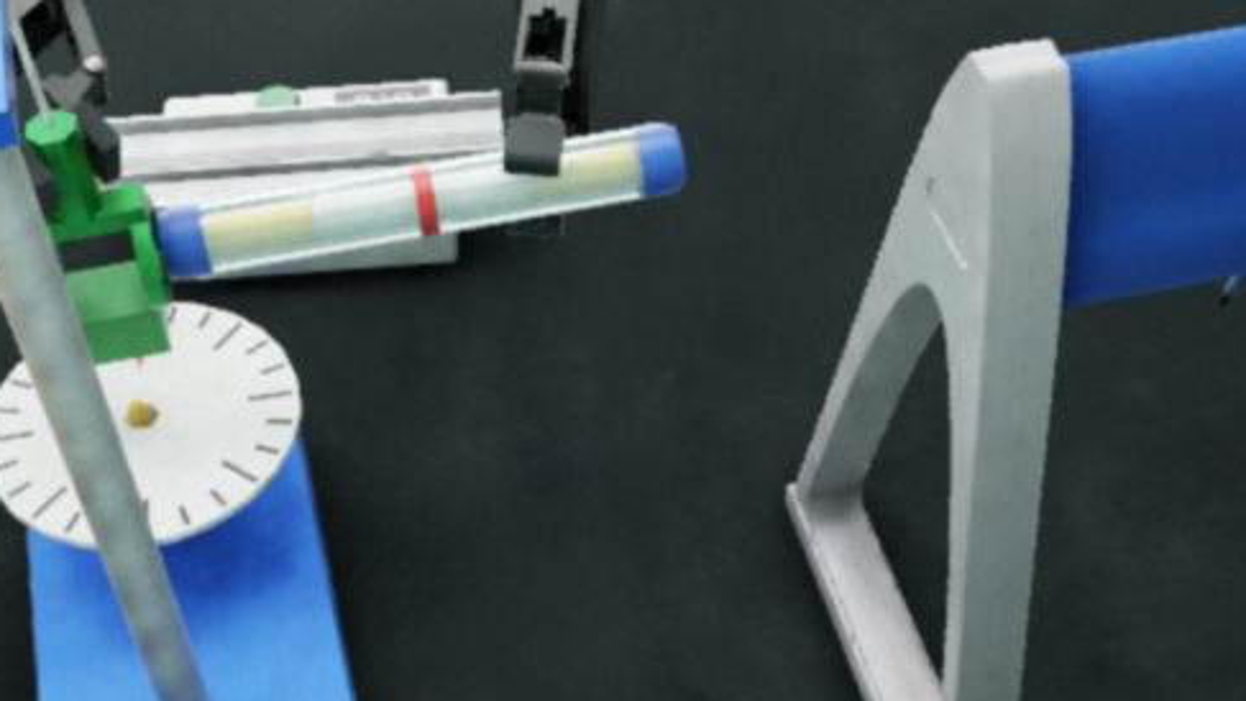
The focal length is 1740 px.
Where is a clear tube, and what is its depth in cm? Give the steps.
Location: (599, 165)
Endpoints: (161, 246), (682, 156)
Apparent size = √((682 − 161)² + (246 − 156)²) = 529 px
Actual size ≈ 17.1 cm
Depth = focal length × actual size ÷ apparent size = 1740 × 17.1 ÷ 529 = 56.2 cm
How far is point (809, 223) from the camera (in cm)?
78.2
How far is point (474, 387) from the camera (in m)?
0.72
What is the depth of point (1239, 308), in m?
0.74
